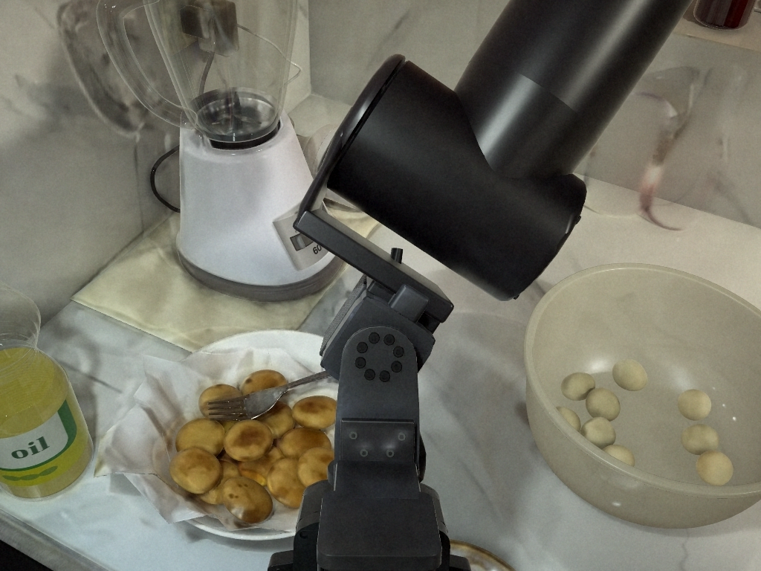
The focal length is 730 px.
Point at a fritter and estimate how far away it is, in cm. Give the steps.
Pixel: (237, 492)
Endpoints: (227, 480), (266, 518)
Size in the image = √((266 - 227)² + (518 - 480)²) = 54 px
True size ≈ 4.5 cm
Depth = focal length · true size / size in the image = 730 · 4.5 / 54 = 60.8 cm
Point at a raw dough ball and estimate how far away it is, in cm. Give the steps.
Pixel: (695, 443)
Endpoints: (681, 444), (717, 433)
Size in the image = √((717 - 681)² + (444 - 433)²) = 38 px
True size ≈ 3.2 cm
Depth = focal length · true size / size in the image = 730 · 3.2 / 38 = 61.5 cm
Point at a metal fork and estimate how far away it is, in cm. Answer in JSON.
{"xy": [258, 402], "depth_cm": 64.8}
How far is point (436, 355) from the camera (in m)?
0.738
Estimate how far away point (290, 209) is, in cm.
74.3
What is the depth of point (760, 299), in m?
0.820
